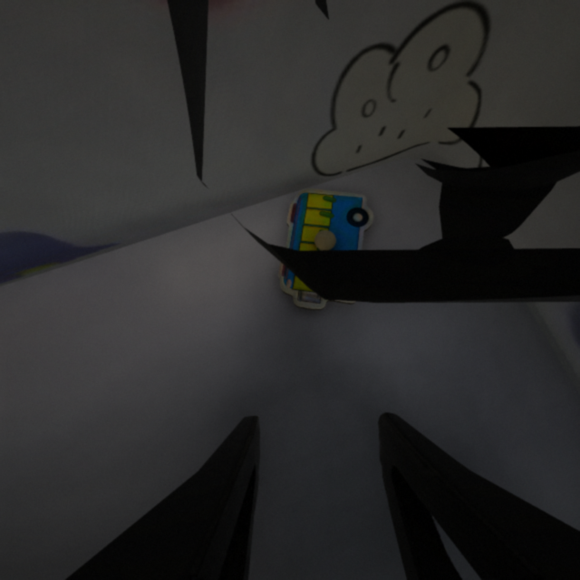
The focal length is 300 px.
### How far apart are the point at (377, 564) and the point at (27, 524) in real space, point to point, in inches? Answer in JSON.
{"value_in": 6.8}

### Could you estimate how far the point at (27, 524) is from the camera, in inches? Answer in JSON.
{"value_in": 5.9}

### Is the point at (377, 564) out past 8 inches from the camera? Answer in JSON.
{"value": false}

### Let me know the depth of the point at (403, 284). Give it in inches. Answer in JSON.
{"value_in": 0.7}

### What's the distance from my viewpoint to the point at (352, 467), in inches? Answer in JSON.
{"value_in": 6.0}

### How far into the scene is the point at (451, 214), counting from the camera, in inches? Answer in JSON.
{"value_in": 0.7}

